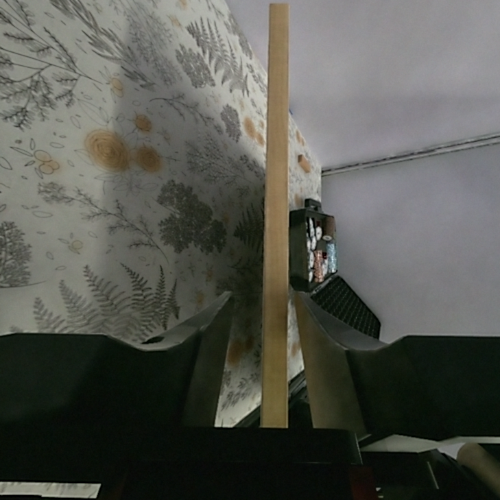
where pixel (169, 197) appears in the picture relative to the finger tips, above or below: above
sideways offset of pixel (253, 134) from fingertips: 1 inch left
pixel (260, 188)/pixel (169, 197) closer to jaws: pixel (169, 197)
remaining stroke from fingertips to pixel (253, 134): 15 inches
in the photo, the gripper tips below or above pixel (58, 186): below
